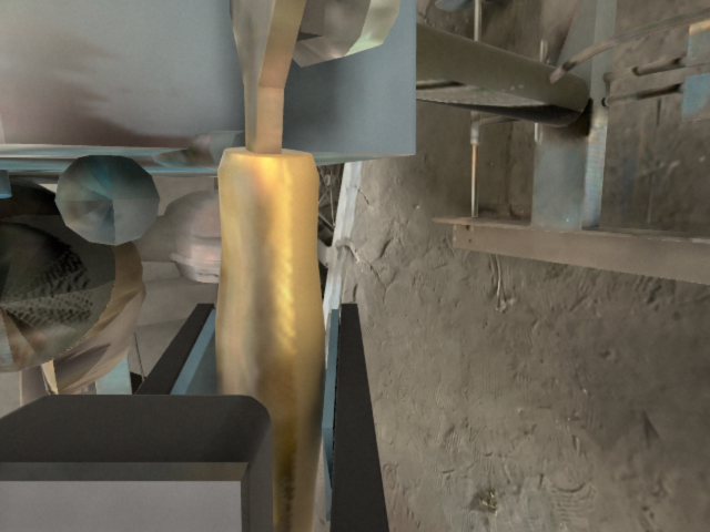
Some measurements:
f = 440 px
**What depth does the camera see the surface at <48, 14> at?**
Roughly 3.8 in.

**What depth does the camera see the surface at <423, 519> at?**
Roughly 55.4 in.

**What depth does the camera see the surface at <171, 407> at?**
Roughly 1.5 in.

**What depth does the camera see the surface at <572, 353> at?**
Roughly 35.2 in.

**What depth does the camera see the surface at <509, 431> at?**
Roughly 41.7 in.

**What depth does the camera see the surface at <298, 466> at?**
Roughly 4.0 in.

